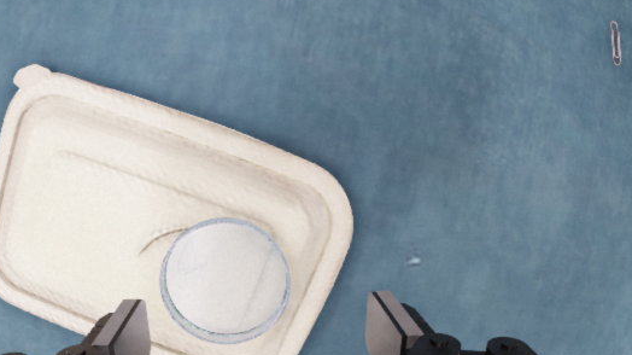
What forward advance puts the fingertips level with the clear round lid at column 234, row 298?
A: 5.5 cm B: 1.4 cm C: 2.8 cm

A

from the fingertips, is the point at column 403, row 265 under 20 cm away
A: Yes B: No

A

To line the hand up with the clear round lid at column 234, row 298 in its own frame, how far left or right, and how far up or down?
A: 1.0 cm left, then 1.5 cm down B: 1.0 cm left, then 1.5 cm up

A

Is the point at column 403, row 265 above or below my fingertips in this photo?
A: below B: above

B

